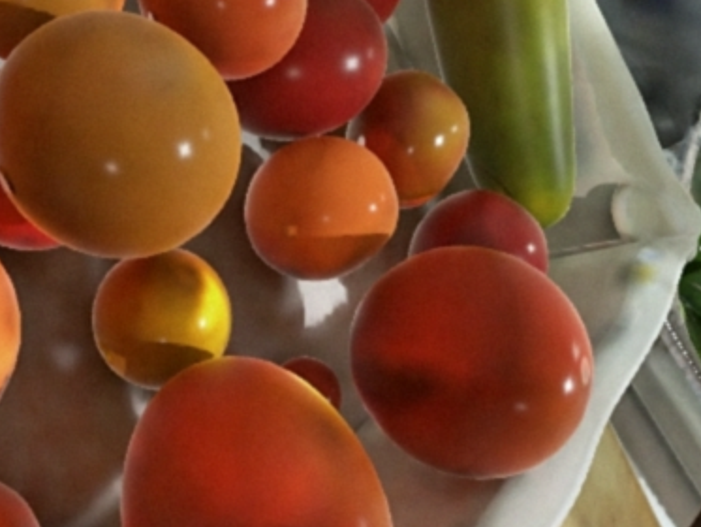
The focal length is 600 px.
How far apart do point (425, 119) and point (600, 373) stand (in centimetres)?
12.5

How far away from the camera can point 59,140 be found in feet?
0.36

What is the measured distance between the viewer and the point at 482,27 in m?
0.29

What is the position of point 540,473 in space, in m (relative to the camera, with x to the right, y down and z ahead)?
(0.061, 0.071, 0.229)

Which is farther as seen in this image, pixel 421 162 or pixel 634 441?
pixel 634 441

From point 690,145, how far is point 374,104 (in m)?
0.34

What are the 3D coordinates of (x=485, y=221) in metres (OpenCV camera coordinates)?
(0.057, -0.021, 0.287)

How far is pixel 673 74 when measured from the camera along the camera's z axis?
2.201 ft

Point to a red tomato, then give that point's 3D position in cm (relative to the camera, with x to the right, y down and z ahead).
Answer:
(233, 469), at (-2.8, 4.6, 13.6)

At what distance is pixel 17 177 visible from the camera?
114 mm

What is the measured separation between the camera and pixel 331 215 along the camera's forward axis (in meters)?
0.22

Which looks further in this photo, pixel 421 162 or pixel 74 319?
pixel 421 162

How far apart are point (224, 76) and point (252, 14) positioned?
26 mm

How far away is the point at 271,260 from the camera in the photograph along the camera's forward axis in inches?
9.34

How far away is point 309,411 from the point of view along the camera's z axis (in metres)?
0.16

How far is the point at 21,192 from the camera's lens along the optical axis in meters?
0.12

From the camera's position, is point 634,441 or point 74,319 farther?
point 634,441

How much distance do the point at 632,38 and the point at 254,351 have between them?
2.042 feet
